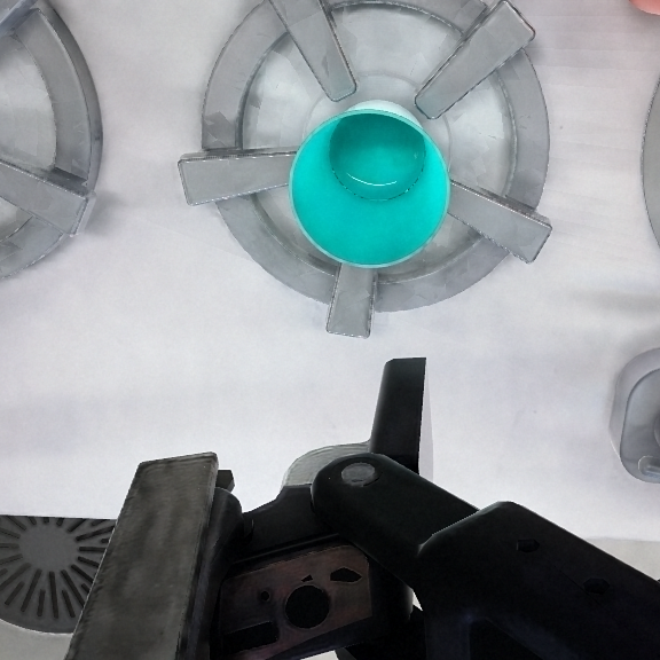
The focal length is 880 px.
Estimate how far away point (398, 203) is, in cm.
32.2
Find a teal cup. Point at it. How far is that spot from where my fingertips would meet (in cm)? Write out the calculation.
Where the fingertips would meet: pixel (652, 368), depth ≈ 16.7 cm
Teal cup: pixel (358, 193), depth ≈ 32.9 cm
Forward = object depth - fingertip depth = 32.9 - 16.7 = 16.2 cm
Right of the fingertips ≈ -7.4 cm
Down from the fingertips ≈ -5.9 cm
Total distance = sqrt(forward^2 + right^2 + down^2) = sqrt(16.2^2 + (-7.4)^2 + (-5.9)^2) = 18.8 cm
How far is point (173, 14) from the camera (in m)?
0.319
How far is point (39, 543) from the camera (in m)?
0.922
